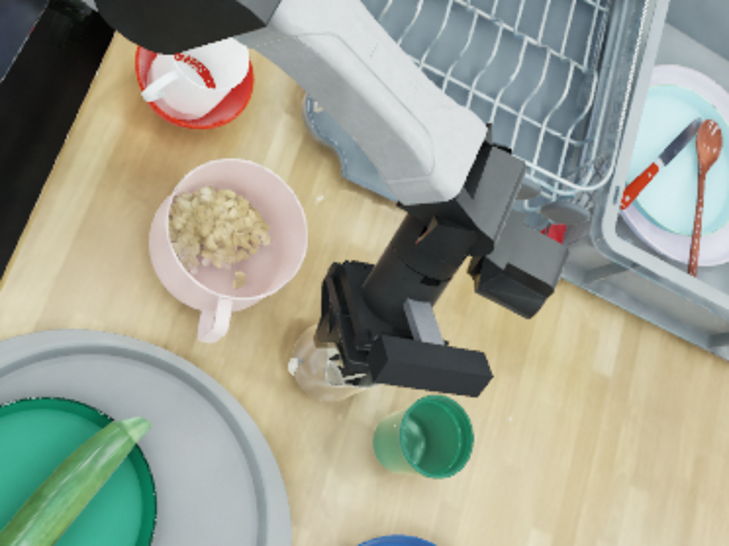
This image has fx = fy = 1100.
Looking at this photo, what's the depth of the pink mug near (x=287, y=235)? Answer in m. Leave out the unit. 1.007
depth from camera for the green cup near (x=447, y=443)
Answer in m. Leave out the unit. 1.042
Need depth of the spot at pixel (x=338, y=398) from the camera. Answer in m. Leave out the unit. 1.023
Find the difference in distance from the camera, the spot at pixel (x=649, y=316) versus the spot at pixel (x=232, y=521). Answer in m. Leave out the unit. 0.237
